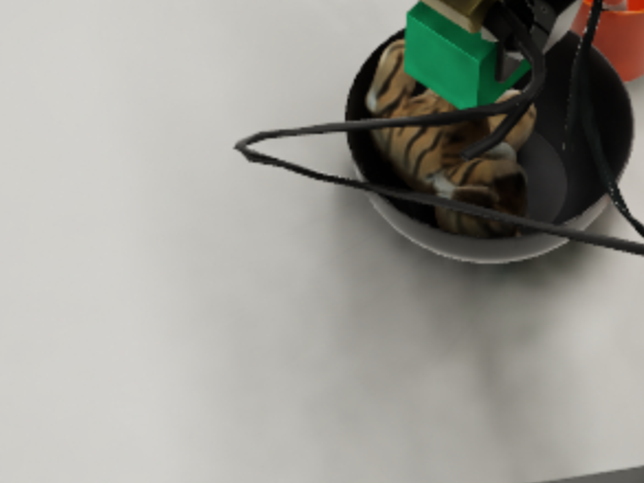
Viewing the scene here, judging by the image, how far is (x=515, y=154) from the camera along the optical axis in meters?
2.008

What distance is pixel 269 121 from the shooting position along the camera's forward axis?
82.41 inches

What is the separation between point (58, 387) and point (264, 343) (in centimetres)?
12.2

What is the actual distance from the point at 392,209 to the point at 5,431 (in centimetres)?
25.5

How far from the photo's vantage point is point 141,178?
2068 mm

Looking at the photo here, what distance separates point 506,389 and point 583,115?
0.251m

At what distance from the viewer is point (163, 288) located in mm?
2024

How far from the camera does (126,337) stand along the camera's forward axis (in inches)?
78.91

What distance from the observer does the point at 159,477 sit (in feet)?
6.402

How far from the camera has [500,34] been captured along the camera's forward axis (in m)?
1.730

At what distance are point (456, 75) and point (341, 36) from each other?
0.226 meters

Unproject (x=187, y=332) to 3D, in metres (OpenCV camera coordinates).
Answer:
(-0.078, 0.053, 2.007)

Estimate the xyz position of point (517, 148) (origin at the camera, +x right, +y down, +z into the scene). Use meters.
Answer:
(0.116, -0.056, 2.048)

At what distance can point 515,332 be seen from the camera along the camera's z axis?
79.11 inches

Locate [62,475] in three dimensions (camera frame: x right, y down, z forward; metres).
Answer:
(-0.147, 0.132, 1.951)

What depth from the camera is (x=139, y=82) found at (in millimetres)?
2109

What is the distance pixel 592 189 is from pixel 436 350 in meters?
0.140
